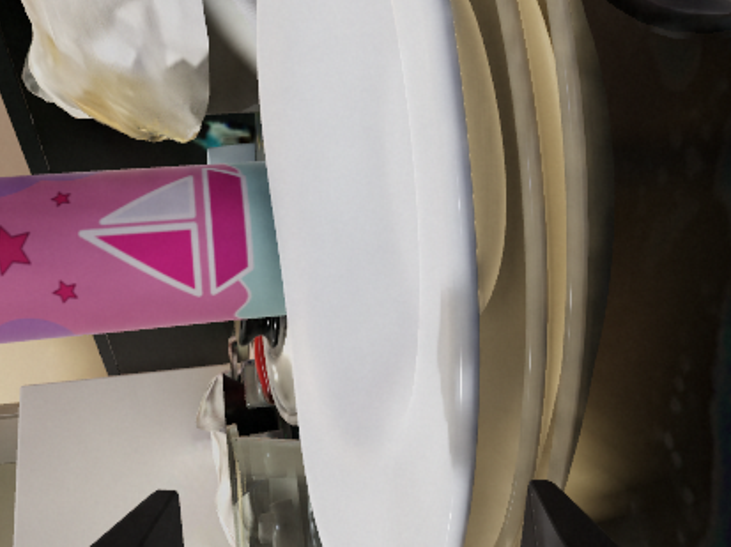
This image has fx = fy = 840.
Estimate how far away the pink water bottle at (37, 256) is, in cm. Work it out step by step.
Real size ≈ 6.9 cm
Edge pixels: (29, 175), (46, 339)
Apparent size = √((46 − 29)² + (339 − 175)²) = 165 px
Distance = focal length × real size / apparent size = 840 × 6.9 / 165 = 35.1 cm
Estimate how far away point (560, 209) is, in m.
0.140
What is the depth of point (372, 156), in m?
0.284
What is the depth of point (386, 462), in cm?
19.2
